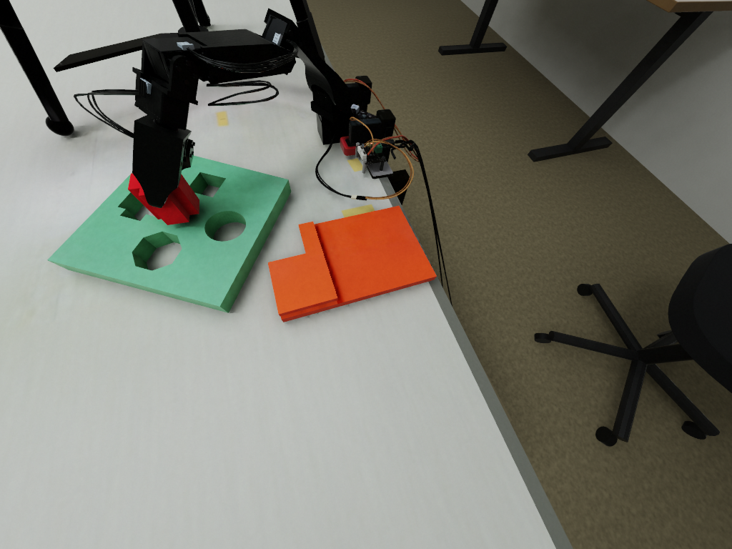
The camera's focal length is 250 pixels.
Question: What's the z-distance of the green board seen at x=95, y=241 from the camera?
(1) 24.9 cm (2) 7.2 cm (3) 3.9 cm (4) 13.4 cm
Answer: 1

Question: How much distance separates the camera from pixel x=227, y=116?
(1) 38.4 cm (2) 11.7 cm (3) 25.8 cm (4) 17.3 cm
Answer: 1

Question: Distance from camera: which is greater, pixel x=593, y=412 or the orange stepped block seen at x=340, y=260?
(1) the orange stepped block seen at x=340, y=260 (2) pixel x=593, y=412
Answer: 2

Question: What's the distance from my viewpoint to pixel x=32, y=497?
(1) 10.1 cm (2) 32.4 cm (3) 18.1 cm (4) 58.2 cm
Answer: 3

